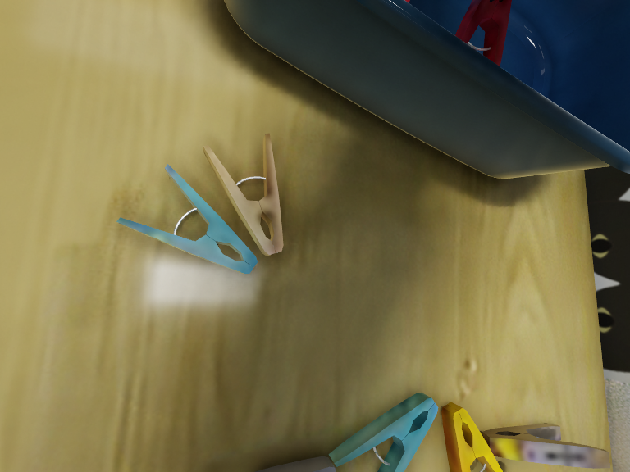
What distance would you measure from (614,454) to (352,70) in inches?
10.93

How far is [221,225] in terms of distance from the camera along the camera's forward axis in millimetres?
133

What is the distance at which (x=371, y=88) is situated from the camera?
0.148m

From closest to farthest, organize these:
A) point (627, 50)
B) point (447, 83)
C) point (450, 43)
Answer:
point (450, 43) → point (447, 83) → point (627, 50)

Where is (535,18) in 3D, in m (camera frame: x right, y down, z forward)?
(0.149, -0.147, 0.213)

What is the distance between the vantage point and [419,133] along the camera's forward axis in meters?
0.171

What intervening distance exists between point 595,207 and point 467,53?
0.192 meters

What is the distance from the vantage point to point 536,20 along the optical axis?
0.702ft

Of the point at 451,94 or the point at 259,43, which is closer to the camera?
the point at 451,94

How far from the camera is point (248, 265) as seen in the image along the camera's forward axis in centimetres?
13.5

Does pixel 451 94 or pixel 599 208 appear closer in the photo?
pixel 451 94

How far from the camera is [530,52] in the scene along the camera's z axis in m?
0.221

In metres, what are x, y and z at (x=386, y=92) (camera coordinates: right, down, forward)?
(0.033, -0.066, 0.146)

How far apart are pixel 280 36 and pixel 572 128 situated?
0.401ft

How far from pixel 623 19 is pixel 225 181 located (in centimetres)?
24.7

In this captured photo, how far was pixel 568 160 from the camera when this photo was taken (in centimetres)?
14.3

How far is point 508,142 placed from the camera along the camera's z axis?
0.147 m
